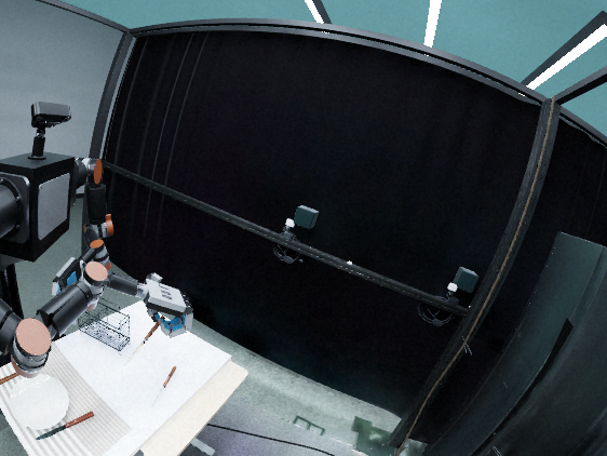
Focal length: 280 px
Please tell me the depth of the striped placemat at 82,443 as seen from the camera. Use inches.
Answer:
16.1 inches
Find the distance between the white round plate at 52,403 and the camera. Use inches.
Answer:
17.9 inches
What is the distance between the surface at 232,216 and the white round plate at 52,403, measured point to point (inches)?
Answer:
50.3 inches
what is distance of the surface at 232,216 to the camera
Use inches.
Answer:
61.7 inches
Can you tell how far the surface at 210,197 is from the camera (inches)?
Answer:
69.3 inches
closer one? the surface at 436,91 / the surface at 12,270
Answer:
the surface at 12,270
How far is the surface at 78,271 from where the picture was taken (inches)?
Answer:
32.5 inches
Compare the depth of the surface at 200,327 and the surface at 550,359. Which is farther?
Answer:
the surface at 200,327
